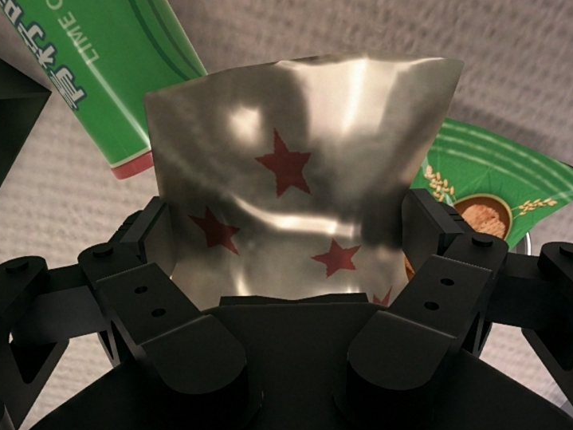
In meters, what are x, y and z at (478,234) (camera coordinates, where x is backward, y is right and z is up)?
(-0.105, 0.048, -0.005)

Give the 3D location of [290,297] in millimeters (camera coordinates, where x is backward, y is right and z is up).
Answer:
(-129, 1, -25)

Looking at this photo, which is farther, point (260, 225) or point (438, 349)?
point (260, 225)

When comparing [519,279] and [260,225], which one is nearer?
[519,279]

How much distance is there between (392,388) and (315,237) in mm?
67

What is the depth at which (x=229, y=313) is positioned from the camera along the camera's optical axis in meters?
0.08

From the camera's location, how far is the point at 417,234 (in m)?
0.13

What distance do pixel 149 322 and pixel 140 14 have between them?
16.3 cm

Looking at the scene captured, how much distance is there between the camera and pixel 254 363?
0.07 metres

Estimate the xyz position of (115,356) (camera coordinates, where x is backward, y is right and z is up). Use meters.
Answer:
(-0.091, -0.037, -0.031)

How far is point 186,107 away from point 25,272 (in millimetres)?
60

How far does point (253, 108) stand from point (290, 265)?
0.152 feet

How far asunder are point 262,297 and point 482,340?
0.179 feet

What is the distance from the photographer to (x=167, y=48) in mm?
195

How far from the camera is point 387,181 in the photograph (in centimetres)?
12.0

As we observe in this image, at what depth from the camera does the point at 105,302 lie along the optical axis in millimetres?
82

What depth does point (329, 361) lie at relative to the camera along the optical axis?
70 mm

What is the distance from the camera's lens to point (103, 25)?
179 millimetres

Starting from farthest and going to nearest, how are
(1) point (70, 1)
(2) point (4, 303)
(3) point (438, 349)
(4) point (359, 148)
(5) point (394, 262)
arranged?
(1) point (70, 1) → (5) point (394, 262) → (4) point (359, 148) → (2) point (4, 303) → (3) point (438, 349)

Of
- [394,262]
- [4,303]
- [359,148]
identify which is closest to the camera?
[4,303]

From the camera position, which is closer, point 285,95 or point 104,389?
point 104,389

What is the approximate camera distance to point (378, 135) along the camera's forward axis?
0.12m

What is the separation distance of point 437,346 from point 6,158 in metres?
0.30
